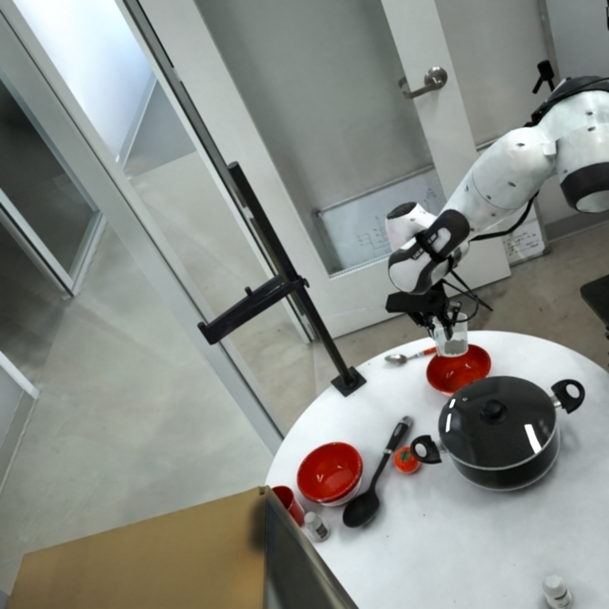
[request] How far is it from the black pot at (x=531, y=475) over to the spot at (x=543, y=83)?
A. 6.0 ft
B. 10.9 ft
[reply] A
[request] How far is the small white bottle at (x=558, y=592) from the black serving spoon at (x=358, y=510)?
A. 0.7 ft
B. 1.6 ft
[reply] B
[request] What is the direct line distance between the glass pot lid at (x=491, y=424) and the red bowl at (x=330, y=477)?
A. 0.7 ft
B. 2.7 ft
C. 5.2 ft
D. 1.4 ft
[reply] D
[request] how far between the spot at (x=47, y=550) and the spot at (x=267, y=306)
A. 4.8 ft
B. 2.9 ft
C. 8.0 ft
D. 1.8 ft
[reply] B
[request] What is the depth value of the spot at (x=543, y=83)?
A. 3.3 ft
B. 14.3 ft
C. 5.4 ft
D. 8.8 ft
[reply] D
[request] how far away is the black serving spoon at (x=358, y=510) from the camera in this shot
A. 5.1 ft
B. 19.8 ft
C. 38.9 ft
D. 10.1 ft
[reply] A
[request] The small white bottle at (x=558, y=592) is less than 9.6 ft from camera, true?
A. Yes
B. No
[reply] A
